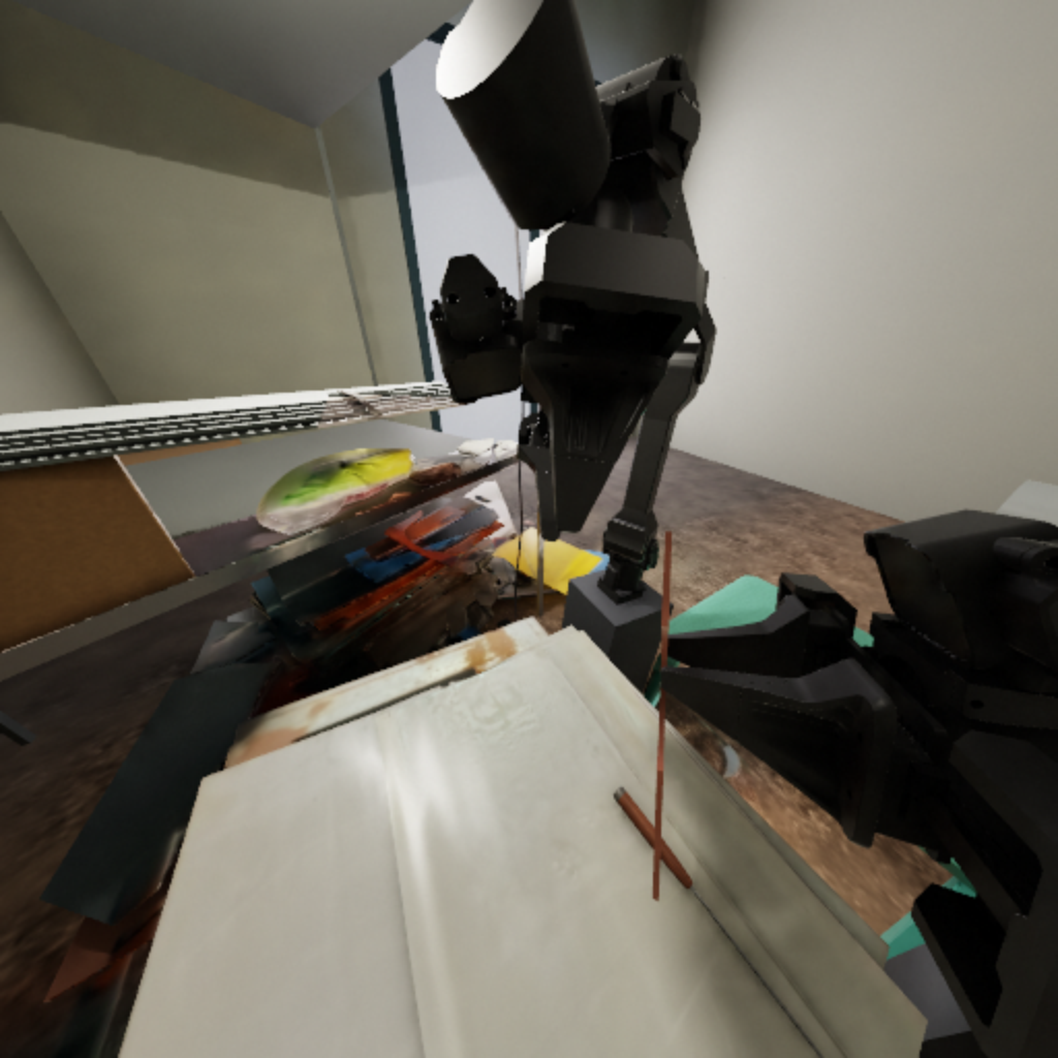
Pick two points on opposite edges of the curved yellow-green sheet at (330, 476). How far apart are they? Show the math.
Actual size ≈ 8.8 cm
Edges: (320, 456), (345, 506)
Size in the image = √((345 − 320)² + (506 − 456)²) = 56 px
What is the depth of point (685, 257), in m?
0.105
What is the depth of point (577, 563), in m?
1.188
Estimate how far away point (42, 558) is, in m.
0.276
